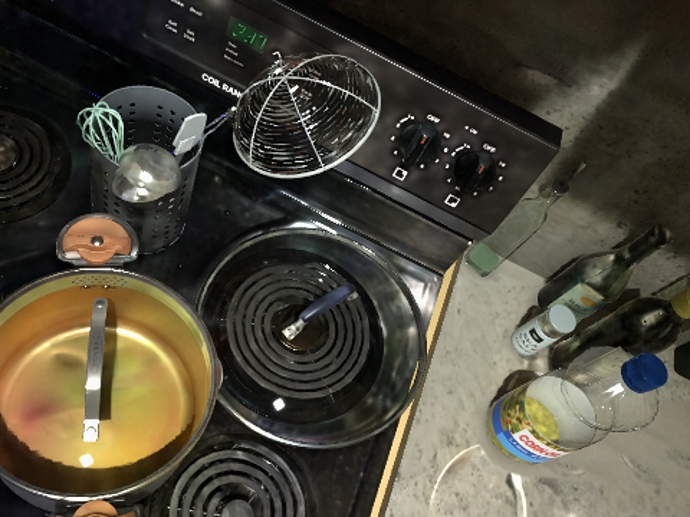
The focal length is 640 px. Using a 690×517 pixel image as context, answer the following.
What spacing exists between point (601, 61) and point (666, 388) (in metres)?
0.572

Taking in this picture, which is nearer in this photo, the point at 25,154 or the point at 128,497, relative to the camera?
the point at 128,497

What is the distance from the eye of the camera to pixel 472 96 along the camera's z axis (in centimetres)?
71.8

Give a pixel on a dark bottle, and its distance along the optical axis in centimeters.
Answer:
(595, 280), 92.6 centimeters

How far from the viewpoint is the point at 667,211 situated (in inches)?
34.42

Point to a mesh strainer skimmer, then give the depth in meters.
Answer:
(247,92), 0.629 meters

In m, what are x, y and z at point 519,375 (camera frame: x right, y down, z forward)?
(0.260, 0.175, 0.963)

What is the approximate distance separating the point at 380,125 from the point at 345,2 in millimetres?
166

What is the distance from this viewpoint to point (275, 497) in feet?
2.344

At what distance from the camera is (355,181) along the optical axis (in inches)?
33.86

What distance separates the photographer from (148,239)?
30.72 inches

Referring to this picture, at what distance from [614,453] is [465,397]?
0.797 ft

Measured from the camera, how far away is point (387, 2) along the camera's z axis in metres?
0.766

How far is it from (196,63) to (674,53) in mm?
536

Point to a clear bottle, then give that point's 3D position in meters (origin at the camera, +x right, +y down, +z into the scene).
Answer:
(617, 397), at (0.295, 0.150, 0.704)

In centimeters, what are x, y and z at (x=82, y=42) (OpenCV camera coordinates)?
(-34.3, -28.3, 82.4)

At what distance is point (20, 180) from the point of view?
79.5cm

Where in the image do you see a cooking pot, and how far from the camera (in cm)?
(84, 240), 63.3 cm

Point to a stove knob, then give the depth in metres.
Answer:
[482,162], 0.729 metres

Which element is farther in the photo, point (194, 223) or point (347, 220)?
point (347, 220)

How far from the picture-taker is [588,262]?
939mm

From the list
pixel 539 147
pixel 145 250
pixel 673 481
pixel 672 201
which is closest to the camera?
pixel 539 147
